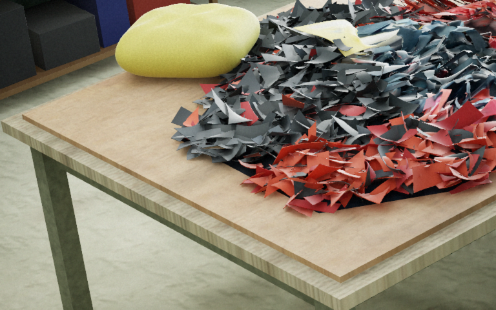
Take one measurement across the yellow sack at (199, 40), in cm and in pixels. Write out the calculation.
Physical size ≈ 42.6 cm
Edges: (119, 40), (256, 40)
Size in pixels = 256 − 119 = 137 px
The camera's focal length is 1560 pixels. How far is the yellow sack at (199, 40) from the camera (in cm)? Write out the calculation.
Depth = focal length × physical size / size in pixels = 1560 × 42.6 / 137 = 485.1 cm
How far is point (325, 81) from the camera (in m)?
4.494
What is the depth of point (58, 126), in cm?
465.2
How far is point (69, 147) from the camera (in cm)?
455.3
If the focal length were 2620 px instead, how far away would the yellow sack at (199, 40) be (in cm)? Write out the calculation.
Depth = focal length × physical size / size in pixels = 2620 × 42.6 / 137 = 814.7 cm
